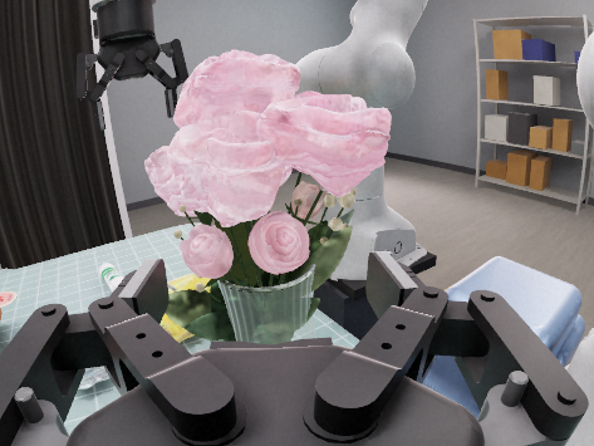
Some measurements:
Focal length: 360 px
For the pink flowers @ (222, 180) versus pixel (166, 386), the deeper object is the pink flowers @ (222, 180).
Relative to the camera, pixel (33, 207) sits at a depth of 119.2 centimeters.
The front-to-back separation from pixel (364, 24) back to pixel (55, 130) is 74.8 centimeters.
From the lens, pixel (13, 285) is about 64.0 centimeters away.
